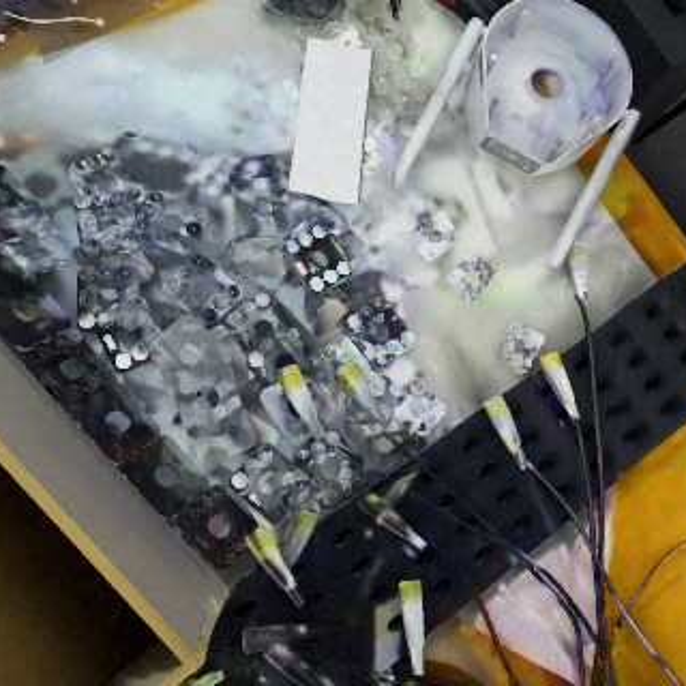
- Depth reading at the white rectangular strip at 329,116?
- 53.1 centimeters.
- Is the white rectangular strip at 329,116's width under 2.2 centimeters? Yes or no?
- No.
